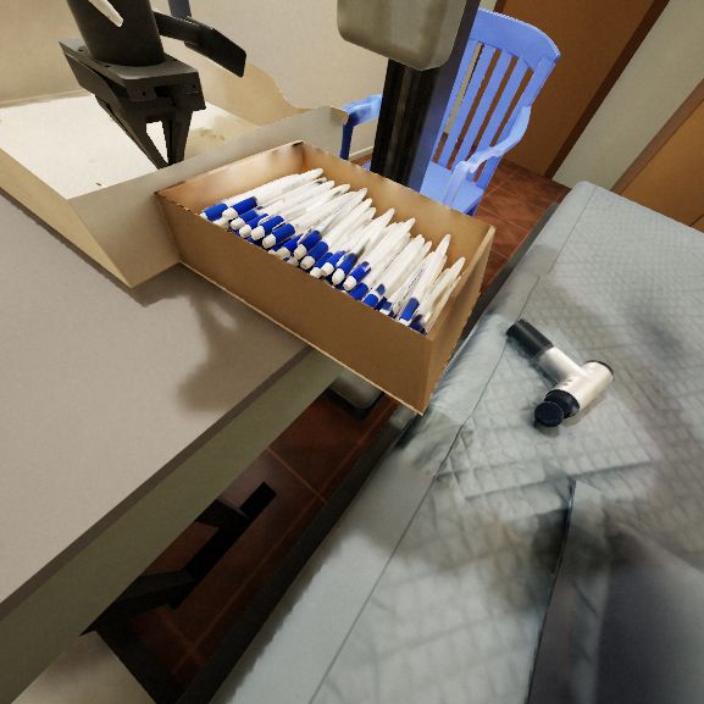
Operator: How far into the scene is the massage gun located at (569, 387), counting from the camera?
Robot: 20.2 inches
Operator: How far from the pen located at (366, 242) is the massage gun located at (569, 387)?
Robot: 19.4 inches
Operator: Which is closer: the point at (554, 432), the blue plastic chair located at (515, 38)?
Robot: The point at (554, 432)
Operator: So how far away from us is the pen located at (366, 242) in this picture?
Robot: 10.1 inches
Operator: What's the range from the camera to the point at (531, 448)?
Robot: 19.3 inches
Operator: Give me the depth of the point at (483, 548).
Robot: 15.5 inches
